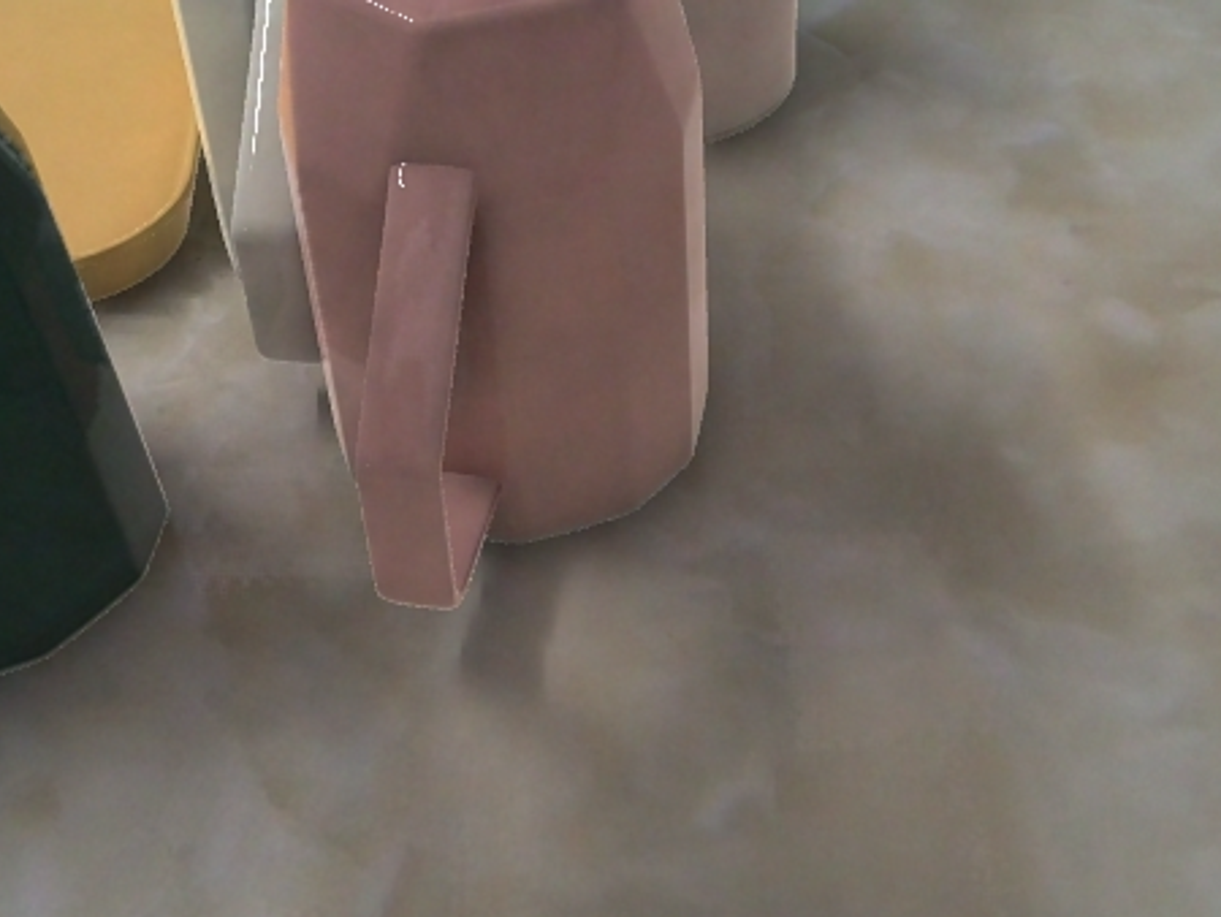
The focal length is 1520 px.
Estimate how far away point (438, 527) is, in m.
0.259
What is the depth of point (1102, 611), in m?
0.291
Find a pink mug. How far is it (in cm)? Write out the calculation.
Pixel: (457, 419)
Endpoints: (312, 306), (704, 298)
Size in pixels = √((704 - 312)² + (306 - 298)²) = 392 px
Real size ≈ 7.6 cm
Depth = focal length · real size / size in pixels = 1520 · 7.6 / 392 = 29.5 cm
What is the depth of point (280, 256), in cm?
30.8
